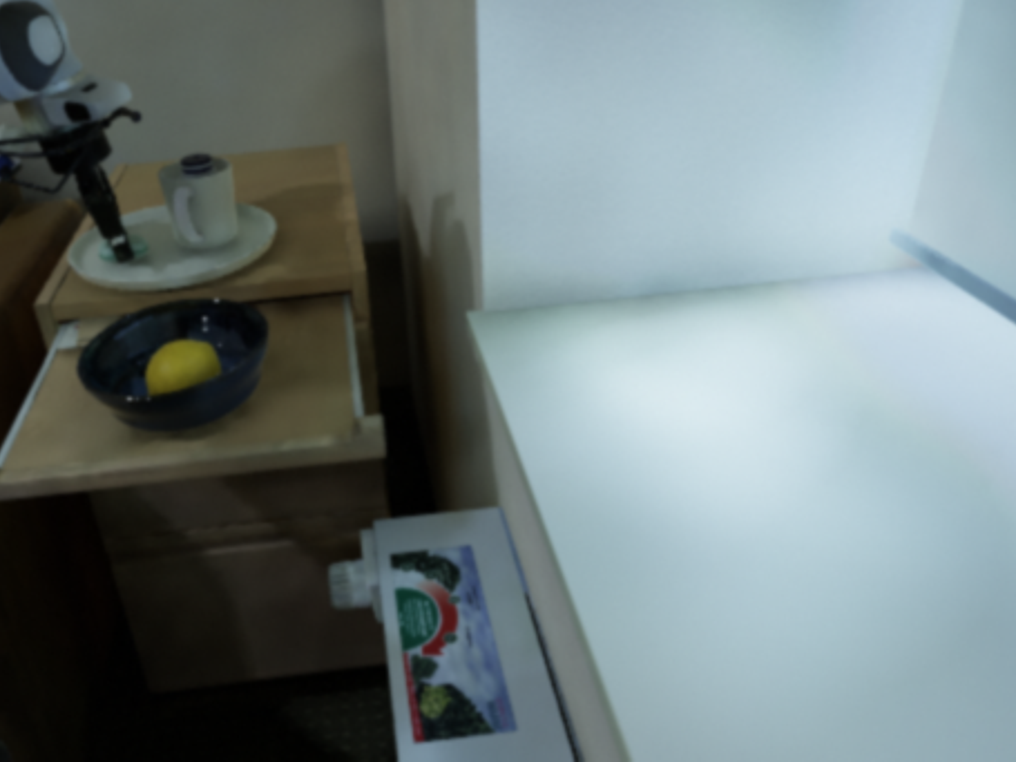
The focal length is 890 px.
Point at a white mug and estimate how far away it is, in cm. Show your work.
Location: (211, 206)
Opposite edges: (167, 206), (234, 200)
Apparent size = sqrt((234 - 167)^2 + (206 - 200)^2) = 67 px
Actual size: about 8.2 cm
Depth = focal length * actual size / apparent size = 890 * 8.2 / 67 = 108.9 cm
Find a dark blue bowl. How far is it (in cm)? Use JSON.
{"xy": [231, 336], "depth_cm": 94.7}
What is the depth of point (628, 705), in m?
0.459
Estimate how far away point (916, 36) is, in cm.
76.4
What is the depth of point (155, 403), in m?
0.802
